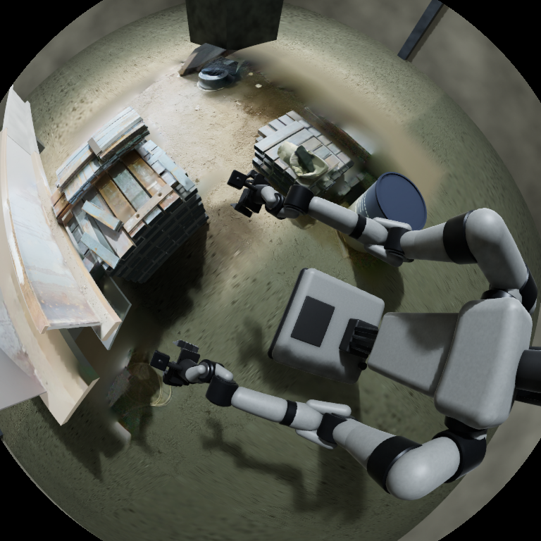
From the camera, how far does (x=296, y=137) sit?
1.088 metres

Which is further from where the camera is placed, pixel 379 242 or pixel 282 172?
pixel 282 172

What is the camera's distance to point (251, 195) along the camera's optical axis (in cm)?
59.5

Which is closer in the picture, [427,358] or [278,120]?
[427,358]

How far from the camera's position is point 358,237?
0.505 metres

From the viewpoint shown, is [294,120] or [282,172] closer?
[282,172]

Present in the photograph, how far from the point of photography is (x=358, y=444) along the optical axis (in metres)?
0.282

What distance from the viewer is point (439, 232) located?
312 millimetres

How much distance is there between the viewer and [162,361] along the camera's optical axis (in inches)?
18.17

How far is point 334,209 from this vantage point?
49.0cm

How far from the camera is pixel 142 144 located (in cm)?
77.5

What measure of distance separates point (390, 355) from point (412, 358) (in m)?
0.077

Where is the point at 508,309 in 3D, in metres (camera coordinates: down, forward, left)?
(0.054, 0.171, -0.331)

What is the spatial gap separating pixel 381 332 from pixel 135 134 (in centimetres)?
111.6

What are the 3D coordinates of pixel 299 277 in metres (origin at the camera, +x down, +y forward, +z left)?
(0.037, 1.080, -0.145)

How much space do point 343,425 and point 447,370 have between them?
0.794 ft

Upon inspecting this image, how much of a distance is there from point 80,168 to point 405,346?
4.197ft
